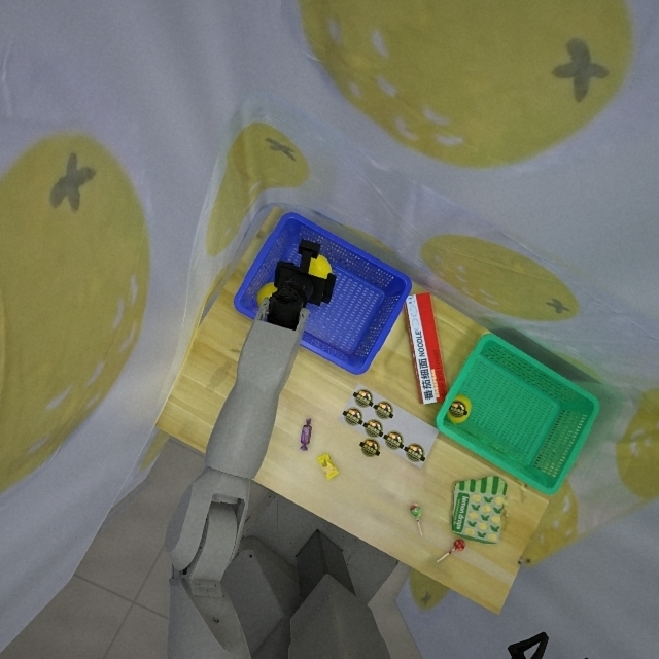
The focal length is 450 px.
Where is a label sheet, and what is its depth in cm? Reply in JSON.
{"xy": [368, 416], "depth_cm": 112.7}
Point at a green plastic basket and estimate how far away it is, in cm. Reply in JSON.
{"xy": [500, 427], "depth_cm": 115.9}
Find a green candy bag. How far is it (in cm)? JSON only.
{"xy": [476, 508], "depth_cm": 113.0}
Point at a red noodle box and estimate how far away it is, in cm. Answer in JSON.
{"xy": [415, 304], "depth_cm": 112.9}
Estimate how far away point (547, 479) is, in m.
1.088
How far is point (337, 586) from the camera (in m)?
1.163
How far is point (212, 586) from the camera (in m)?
0.710
